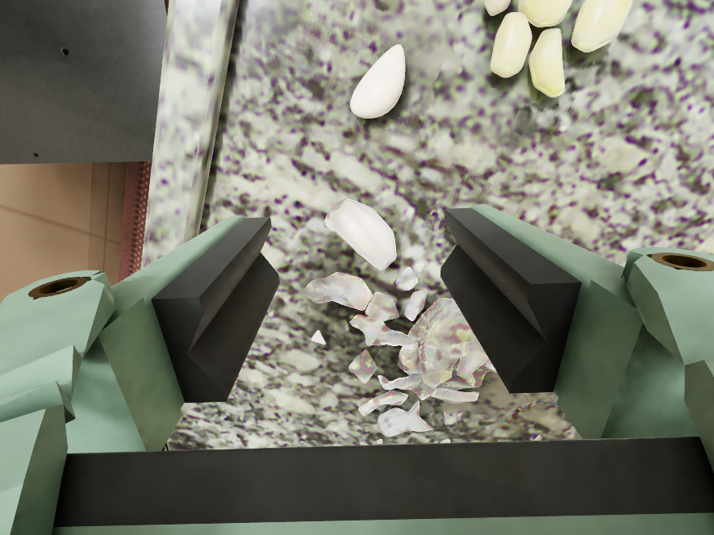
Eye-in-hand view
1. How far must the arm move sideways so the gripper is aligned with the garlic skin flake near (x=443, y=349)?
right by 1.6 inches
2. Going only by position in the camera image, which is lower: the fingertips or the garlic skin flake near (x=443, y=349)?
the garlic skin flake near (x=443, y=349)
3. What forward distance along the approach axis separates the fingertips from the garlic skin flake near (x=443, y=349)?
1.2 inches
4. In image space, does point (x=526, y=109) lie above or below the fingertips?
above
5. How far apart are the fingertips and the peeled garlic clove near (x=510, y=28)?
3.4 inches
